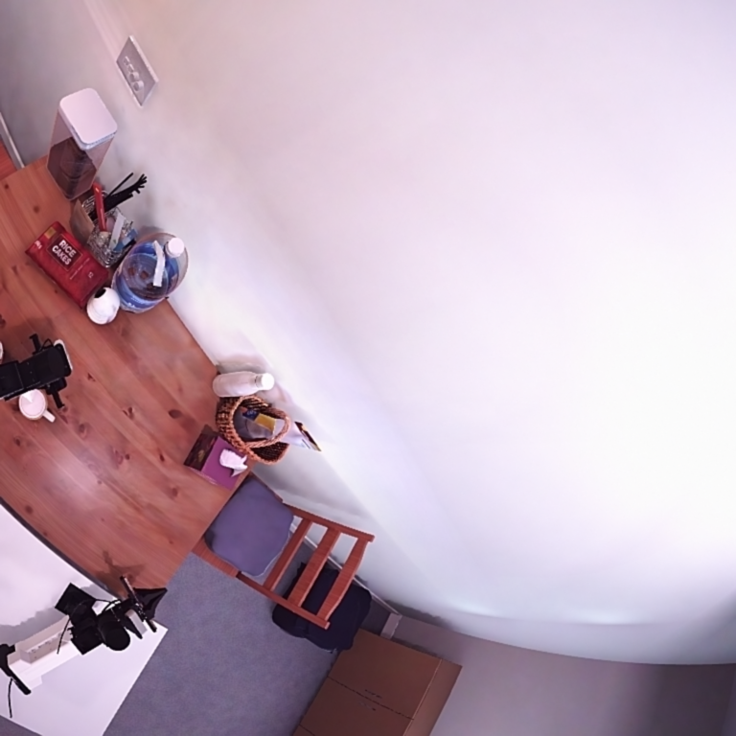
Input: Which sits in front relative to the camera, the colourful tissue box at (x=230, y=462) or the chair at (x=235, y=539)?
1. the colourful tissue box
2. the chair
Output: 1.
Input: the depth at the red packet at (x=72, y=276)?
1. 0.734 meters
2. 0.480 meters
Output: 1.
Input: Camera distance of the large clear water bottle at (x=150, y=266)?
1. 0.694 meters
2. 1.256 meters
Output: 1.
